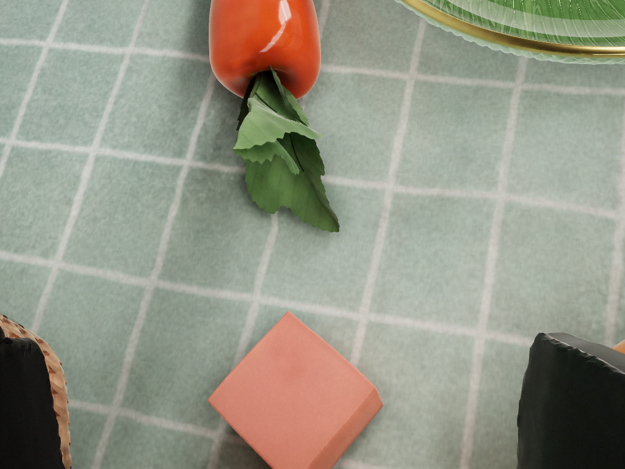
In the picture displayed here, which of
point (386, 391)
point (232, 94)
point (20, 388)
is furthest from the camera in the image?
point (232, 94)

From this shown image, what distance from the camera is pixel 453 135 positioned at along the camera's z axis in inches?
10.07

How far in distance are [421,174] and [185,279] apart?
92 mm

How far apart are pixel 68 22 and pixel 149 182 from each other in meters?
0.092

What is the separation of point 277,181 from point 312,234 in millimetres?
23

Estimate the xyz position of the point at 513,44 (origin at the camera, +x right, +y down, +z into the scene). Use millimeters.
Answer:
(62, -59, 219)

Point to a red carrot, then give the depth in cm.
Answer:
(254, 57), 24.2 cm

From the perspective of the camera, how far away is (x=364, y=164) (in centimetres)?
25.8

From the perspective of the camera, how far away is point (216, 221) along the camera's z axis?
261 mm

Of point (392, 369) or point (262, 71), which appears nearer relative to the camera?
point (392, 369)

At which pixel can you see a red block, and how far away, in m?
(287,380), 0.200 m

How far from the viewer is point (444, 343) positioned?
231 millimetres

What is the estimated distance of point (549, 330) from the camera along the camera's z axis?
226 mm

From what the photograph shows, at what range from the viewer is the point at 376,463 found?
8.68 inches

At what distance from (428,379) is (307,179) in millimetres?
80

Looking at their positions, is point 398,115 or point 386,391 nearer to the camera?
point 386,391

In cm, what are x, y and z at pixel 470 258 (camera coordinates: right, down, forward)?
(5.3, 0.8, 23.8)

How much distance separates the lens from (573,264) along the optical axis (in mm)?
232

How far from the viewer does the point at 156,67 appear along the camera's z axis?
11.43 inches
